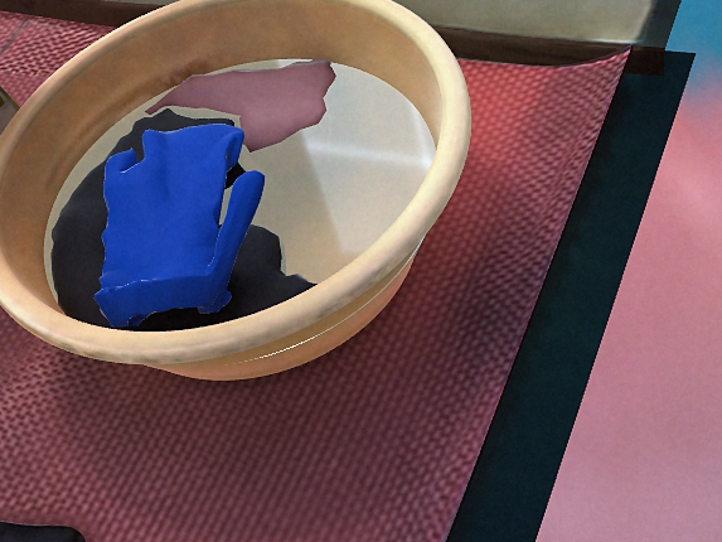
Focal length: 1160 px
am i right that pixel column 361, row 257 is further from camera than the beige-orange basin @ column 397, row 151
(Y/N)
N

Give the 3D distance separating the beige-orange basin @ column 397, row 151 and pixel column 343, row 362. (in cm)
16.7 centimeters

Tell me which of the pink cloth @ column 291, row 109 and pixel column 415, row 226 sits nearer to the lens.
Should be pixel column 415, row 226.

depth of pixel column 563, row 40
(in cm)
Close to 98.7 centimeters.

